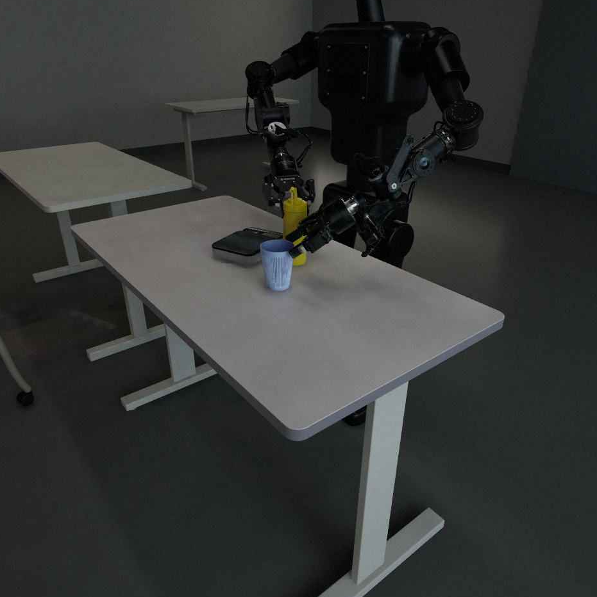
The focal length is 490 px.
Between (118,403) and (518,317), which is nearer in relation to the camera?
(118,403)

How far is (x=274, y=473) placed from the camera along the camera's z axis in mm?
1631

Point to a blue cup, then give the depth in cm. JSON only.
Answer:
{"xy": [276, 269], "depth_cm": 114.1}

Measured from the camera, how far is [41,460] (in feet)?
5.483

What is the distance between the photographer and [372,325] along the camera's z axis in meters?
1.038

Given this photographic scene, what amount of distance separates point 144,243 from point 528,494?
1.433m

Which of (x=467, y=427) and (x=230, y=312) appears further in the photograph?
(x=467, y=427)

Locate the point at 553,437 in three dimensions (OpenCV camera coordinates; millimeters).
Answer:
(930, 507, 1790)

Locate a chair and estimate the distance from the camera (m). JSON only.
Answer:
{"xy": [25, 398], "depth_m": 1.898}

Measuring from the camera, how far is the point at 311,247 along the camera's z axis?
1.079 meters

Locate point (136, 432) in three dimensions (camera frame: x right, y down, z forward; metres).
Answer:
(-0.597, 0.495, 1.796)

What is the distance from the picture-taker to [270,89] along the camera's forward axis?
1.437 meters

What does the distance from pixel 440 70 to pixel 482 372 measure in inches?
54.55

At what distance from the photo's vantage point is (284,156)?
1303mm

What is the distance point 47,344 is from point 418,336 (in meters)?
1.950

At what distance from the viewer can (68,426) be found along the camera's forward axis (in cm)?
182.0

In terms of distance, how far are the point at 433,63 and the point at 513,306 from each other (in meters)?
1.815

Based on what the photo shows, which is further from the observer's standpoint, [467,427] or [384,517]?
[467,427]

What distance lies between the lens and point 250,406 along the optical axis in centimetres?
192.7
